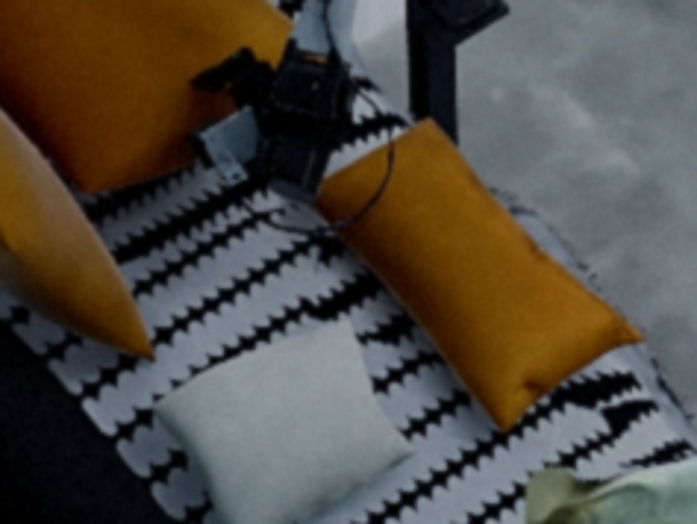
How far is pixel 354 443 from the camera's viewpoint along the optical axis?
14.452 ft

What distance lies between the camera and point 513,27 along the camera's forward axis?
529.2cm

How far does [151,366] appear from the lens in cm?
456.4

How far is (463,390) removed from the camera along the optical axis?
4522 millimetres

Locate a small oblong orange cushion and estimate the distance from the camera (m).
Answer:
[448,222], 4.526 m

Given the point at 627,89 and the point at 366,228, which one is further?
the point at 627,89

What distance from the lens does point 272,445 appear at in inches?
173.11

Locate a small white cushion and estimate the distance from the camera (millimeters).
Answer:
[298,413], 4418 millimeters

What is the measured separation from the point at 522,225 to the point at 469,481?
359 millimetres

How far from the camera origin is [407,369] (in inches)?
178.69

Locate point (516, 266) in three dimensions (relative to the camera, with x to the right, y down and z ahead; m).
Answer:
(0.184, 0.005, 4.492)

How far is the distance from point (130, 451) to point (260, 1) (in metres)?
0.56

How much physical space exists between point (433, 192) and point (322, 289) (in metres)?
0.17

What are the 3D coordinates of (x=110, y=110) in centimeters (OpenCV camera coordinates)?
(-26.4, -16.8, 453.7)

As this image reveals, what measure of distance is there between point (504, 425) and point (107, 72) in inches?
23.55

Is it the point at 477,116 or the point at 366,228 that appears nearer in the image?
the point at 366,228

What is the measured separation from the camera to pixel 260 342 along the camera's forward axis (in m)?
4.57

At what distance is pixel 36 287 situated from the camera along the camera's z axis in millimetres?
4323
